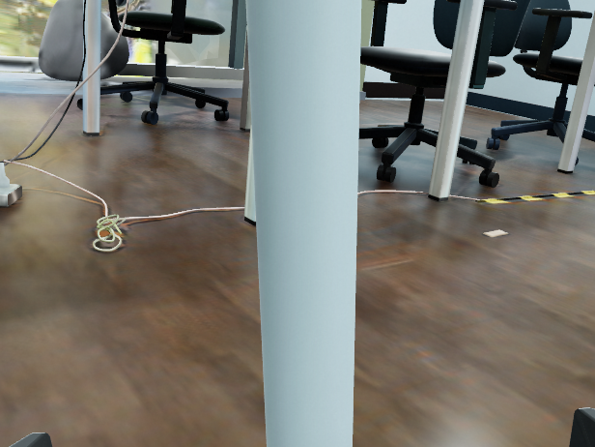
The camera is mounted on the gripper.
[request] For this image, is the camera closer to the cord at [103, 227] or not, when compared with the spot at [382, 415]?
[reply] No.
[request] how far away is the spot at [492, 353] from the camera in this shot
Use a full sentence.
[reply] As far as I can tell, the spot at [492, 353] is 110.5cm from the camera.
[request] From where this photo was taken, how far away is the white power strip at [10, 192]? Use a full sentence.
[reply] Looking through the camera, the white power strip at [10, 192] is about 158.5cm away.
[request] I want to know how far the spot at [343, 4] is from the camera. Use a full sentence.
[reply] The spot at [343, 4] has a depth from the camera of 8.8cm.
[request] Which one is deeper in the image, the spot at [569, 390] or the spot at [245, 304]? Use a full sentence.
[reply] Seen from the camera, of the spot at [245, 304] and the spot at [569, 390] the further one is the spot at [245, 304].
[request] Range to the spot at [419, 280]? Use a full sentence.
[reply] The distance from the camera to the spot at [419, 280] is 139.6cm.
